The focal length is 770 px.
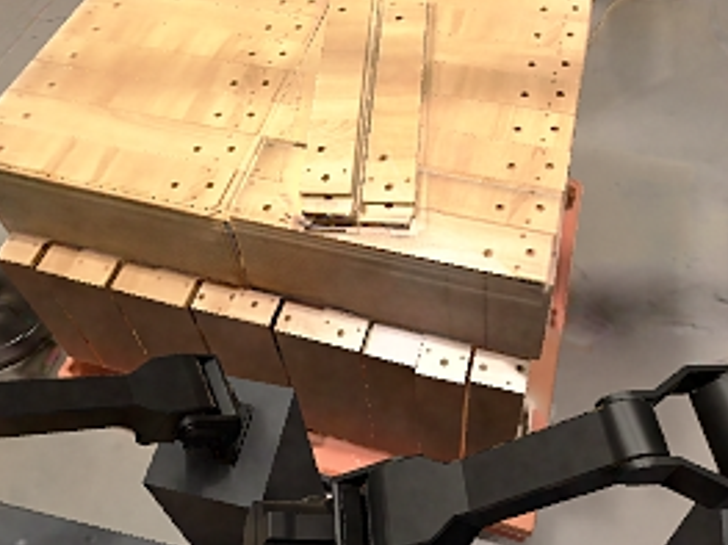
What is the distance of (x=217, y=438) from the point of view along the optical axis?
2.786 ft

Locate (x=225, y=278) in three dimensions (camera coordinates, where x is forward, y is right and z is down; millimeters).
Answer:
(1554, -276, -1)

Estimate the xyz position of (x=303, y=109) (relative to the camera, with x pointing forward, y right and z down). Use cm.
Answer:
(145.8, -11.9, -32.4)

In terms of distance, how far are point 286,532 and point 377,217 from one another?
734 millimetres

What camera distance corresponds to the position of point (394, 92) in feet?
4.668

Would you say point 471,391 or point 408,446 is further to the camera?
point 408,446

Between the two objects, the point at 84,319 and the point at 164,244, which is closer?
the point at 164,244

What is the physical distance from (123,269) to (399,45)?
738 millimetres

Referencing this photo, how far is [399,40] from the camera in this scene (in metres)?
1.500

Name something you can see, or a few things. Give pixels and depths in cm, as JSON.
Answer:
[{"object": "piled board", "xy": [280, 23], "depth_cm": 159.9}, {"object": "drilled board", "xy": [341, 59], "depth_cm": 143.9}]

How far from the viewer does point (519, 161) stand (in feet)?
4.439

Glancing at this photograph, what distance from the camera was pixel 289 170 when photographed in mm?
1401

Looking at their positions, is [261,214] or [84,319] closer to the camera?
[261,214]

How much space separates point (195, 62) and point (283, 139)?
308 millimetres

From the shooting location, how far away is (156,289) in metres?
1.588

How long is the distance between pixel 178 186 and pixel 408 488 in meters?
0.911

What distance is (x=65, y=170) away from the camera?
1.418 meters

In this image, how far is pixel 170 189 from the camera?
54.18 inches
